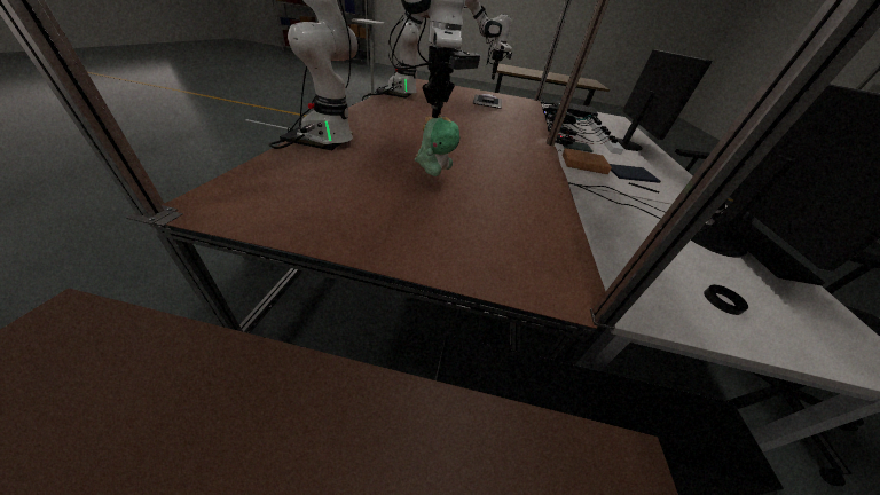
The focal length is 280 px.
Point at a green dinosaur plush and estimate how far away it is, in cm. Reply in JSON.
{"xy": [444, 143], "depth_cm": 88.3}
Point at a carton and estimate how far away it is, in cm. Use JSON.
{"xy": [588, 159], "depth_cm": 136.9}
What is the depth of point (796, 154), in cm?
80.1
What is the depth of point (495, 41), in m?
1.876
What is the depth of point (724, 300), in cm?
76.3
